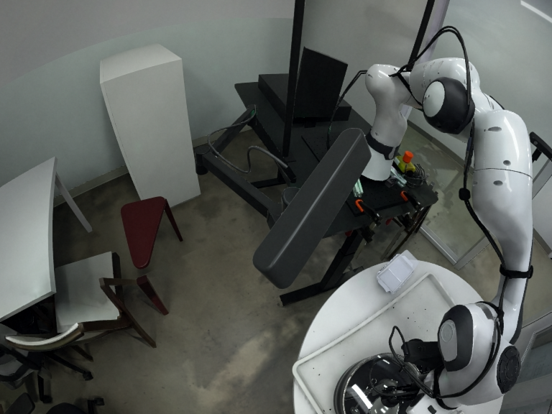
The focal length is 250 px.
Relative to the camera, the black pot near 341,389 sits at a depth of 50.1 centimeters.
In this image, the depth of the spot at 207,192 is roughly 195.2 centimeters.
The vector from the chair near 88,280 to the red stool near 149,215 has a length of 48.6 centimeters.
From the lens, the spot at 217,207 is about 186.1 centimeters away.
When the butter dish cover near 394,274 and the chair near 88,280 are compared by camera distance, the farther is the chair.
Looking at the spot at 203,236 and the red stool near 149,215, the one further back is the spot at 203,236.
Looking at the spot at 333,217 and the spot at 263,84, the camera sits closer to the spot at 333,217.
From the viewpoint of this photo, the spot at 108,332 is 73.7 centimeters away.
